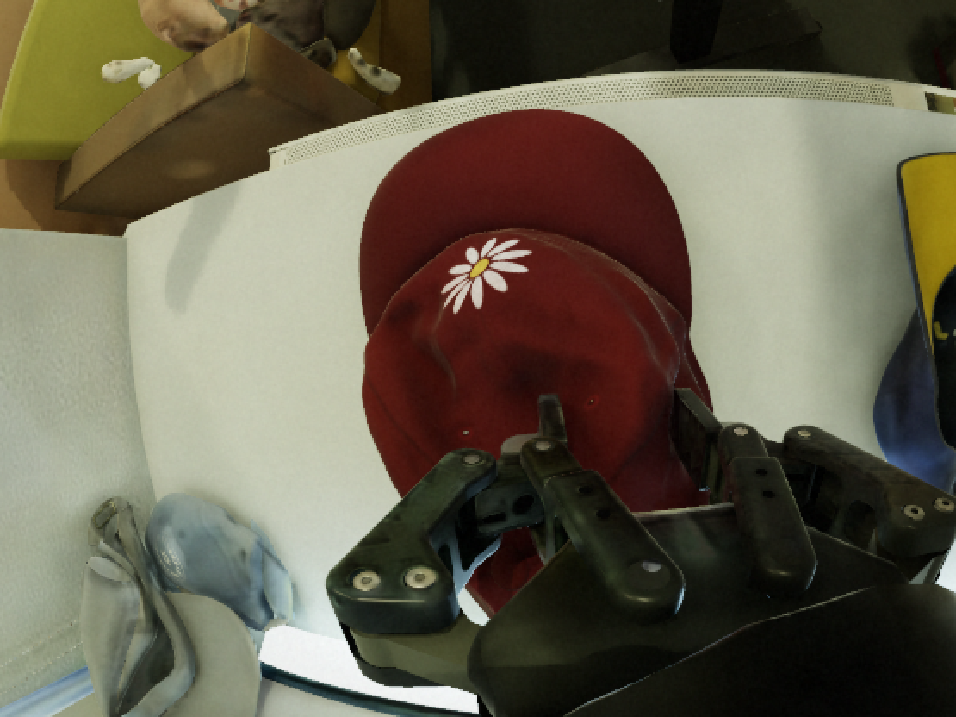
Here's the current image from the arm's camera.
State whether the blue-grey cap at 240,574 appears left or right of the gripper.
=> Left
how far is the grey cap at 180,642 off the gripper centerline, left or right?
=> 355 mm left
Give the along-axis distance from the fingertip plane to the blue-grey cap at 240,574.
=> 123 mm
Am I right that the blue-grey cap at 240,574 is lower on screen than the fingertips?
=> Yes
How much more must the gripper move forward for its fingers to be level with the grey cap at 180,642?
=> 51 mm
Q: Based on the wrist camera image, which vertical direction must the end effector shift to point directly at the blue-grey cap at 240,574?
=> Down
